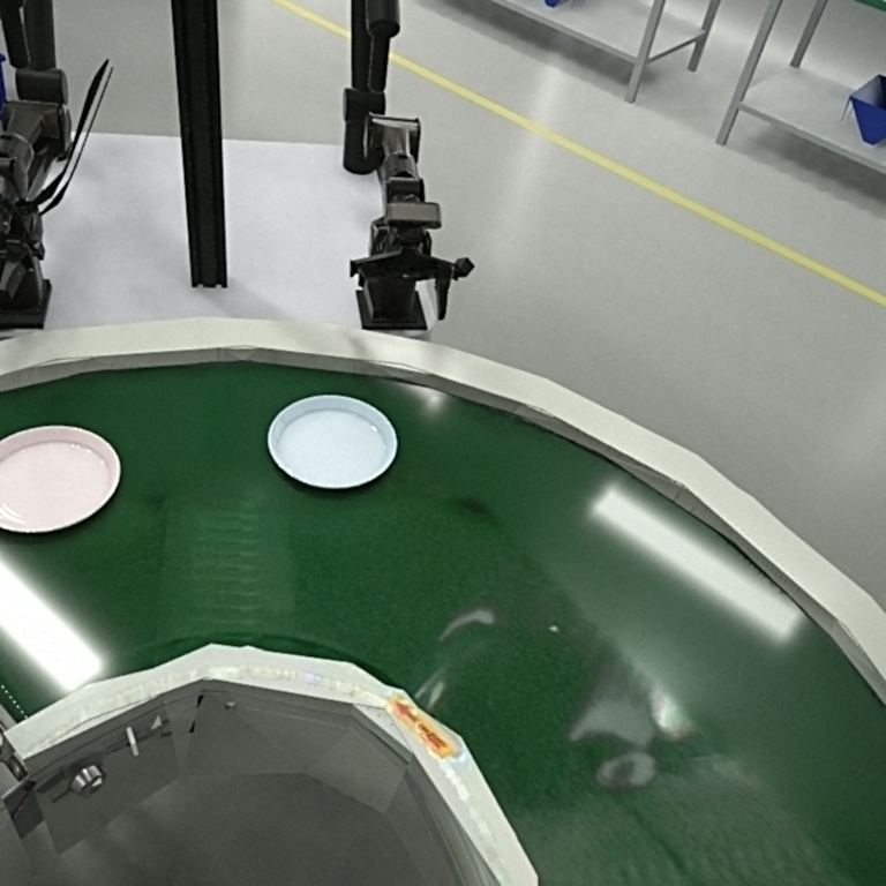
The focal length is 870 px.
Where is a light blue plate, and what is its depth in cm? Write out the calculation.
Position in the image: (329, 442)
Opposite edges: (269, 442), (396, 442)
Span in pixels = 396 − 269 = 127 px
Actual span ≈ 17.9 cm
Depth = focal length × actual span / span in pixels = 870 × 17.9 / 127 = 122.6 cm
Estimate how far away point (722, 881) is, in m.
0.902
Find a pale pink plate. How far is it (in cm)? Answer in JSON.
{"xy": [49, 493], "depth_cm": 112.0}
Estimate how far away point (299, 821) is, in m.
1.671
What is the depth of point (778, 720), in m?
1.044
